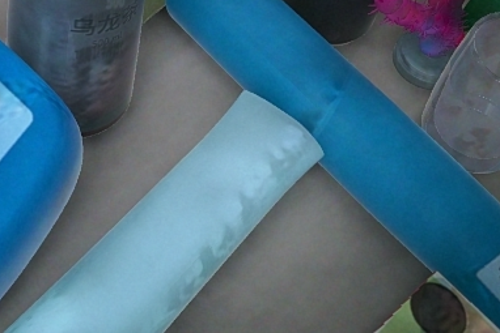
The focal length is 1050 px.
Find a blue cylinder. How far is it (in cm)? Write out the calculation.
Location: (457, 233)
Endpoints: (345, 190), (412, 120)
Apparent span = √((412 - 345)² + (190 - 120)²) = 97 px
Real span ≈ 4.5 cm
Distance from the camera = focal length × real span / apparent span = 1050 × 4.5 / 97 = 48.7 cm
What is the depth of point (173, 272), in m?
0.43
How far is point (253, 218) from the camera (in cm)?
46.1
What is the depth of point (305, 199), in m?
0.51
